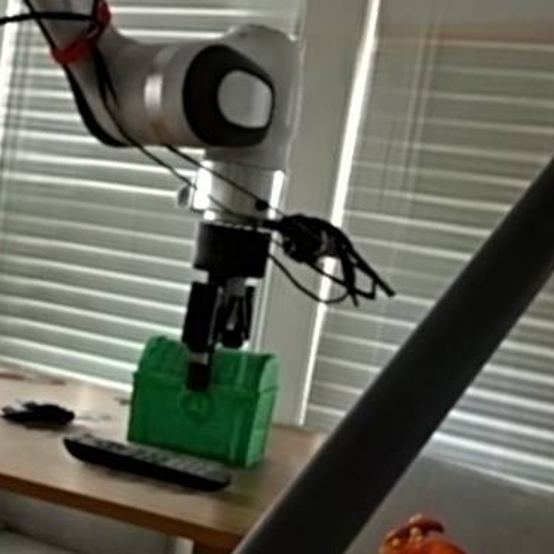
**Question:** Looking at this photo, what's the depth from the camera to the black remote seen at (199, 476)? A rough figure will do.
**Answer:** 80 centimeters

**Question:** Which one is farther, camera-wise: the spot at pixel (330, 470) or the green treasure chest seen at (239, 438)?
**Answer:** the green treasure chest seen at (239, 438)

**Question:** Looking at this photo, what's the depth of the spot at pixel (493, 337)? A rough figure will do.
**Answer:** 37 centimeters

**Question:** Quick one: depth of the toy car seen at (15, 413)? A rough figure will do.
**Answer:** 95 centimeters

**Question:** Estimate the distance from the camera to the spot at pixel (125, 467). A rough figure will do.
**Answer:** 82 centimeters

